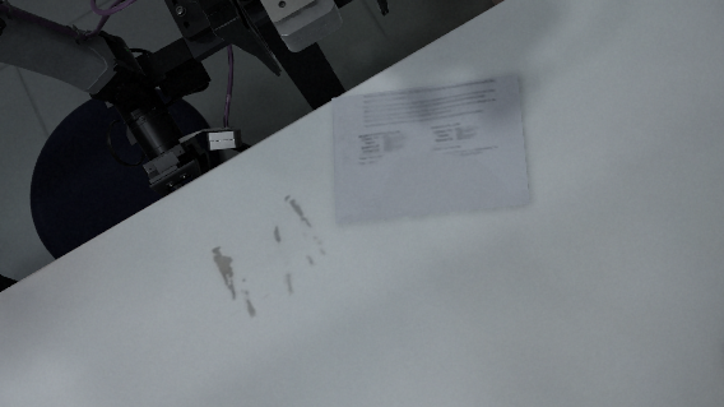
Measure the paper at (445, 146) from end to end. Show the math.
True span ≈ 20.9 cm
Opposite edges: (334, 158), (523, 138)
Span in pixels = sqrt((523 - 334)^2 + (158 - 138)^2) = 190 px
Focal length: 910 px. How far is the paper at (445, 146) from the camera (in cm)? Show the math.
Distance from the camera = focal length * true span / span in pixels = 910 * 20.9 / 190 = 100.1 cm
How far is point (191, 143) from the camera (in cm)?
121.3
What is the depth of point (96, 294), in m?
1.016
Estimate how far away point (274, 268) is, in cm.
98.5
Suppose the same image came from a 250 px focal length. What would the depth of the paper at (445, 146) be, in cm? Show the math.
Distance from the camera = focal length * true span / span in pixels = 250 * 20.9 / 190 = 27.5 cm
